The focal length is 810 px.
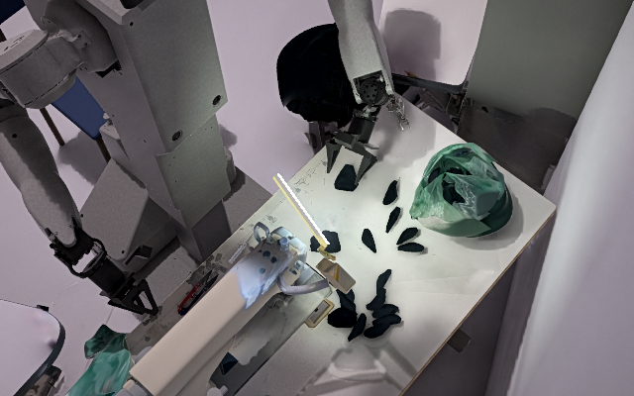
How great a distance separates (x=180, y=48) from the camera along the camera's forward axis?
4.983 ft

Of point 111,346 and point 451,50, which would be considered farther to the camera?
point 451,50

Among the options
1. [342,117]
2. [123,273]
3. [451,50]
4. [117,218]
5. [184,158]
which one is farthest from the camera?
[342,117]

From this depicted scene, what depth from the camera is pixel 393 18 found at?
222.9cm

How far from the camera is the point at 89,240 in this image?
1.664m

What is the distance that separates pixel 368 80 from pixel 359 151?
168 millimetres

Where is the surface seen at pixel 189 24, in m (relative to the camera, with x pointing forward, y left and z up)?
(1.496, 0.235, 0.321)

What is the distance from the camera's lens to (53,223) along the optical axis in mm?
1647

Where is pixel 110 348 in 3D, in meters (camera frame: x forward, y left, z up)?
(1.786, 0.455, -0.333)

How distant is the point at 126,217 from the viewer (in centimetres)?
233.1

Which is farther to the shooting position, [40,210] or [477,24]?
[477,24]

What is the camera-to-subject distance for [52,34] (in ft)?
4.746

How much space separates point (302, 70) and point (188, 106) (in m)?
1.033

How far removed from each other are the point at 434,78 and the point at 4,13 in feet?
4.080

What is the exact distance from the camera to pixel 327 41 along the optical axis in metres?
2.697

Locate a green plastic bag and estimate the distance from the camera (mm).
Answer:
(476,191), 1821 mm

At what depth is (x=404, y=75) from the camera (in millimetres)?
2137

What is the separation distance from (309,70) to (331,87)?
0.099 metres
